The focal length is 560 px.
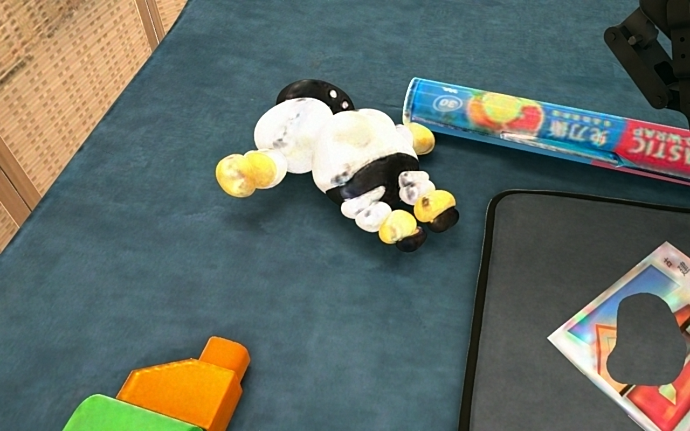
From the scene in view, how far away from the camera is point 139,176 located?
0.507 m

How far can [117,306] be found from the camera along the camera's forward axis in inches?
16.42

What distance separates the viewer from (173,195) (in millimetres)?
491

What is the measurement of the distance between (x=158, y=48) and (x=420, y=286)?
42.4 centimetres

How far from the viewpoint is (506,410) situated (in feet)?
1.165

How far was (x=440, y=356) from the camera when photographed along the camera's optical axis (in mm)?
386

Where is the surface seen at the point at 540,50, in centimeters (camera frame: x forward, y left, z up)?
(62.5, -21.8, 18.4)

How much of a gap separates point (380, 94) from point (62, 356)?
1.228ft

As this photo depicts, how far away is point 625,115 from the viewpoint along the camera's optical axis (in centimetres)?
55.0

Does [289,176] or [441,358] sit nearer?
[441,358]

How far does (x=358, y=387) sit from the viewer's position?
373 mm

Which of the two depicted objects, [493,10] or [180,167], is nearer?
[180,167]

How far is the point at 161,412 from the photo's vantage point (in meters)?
0.332

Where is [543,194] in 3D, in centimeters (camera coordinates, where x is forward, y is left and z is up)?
(47.4, -16.7, 1.8)

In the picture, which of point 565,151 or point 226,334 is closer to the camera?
point 226,334

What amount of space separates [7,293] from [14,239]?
0.055 metres

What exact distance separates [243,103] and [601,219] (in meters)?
0.354
